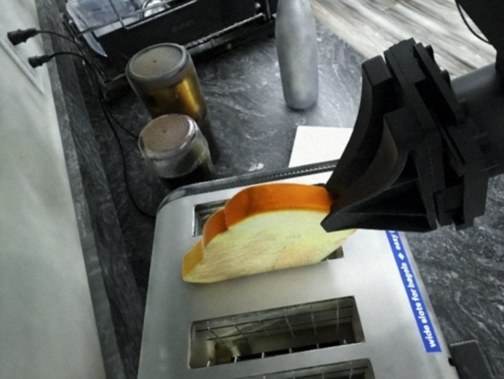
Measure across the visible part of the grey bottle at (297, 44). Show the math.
True size ≈ 7.0 cm
Endpoints: (276, 47), (317, 42)
Apparent size = √((317 - 276)² + (47 - 42)²) = 41 px
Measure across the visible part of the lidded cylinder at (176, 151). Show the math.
True size ≈ 8.1 cm
Endpoints: (145, 161), (207, 142)
Apparent size = √((207 - 145)² + (161 - 142)²) = 65 px
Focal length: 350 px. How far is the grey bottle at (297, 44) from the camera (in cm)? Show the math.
Distance = focal length × true size / apparent size = 350 × 7.0 / 41 = 59.8 cm
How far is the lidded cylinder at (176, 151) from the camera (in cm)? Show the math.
Distance = focal length × true size / apparent size = 350 × 8.1 / 65 = 43.6 cm
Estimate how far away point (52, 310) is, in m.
0.311
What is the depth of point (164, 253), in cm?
32.6
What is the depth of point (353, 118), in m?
0.657
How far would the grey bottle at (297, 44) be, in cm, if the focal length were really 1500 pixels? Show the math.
Distance = focal length × true size / apparent size = 1500 × 7.0 / 41 = 256.1 cm
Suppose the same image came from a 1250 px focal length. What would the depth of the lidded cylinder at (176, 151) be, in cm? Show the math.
Distance = focal length × true size / apparent size = 1250 × 8.1 / 65 = 155.8 cm
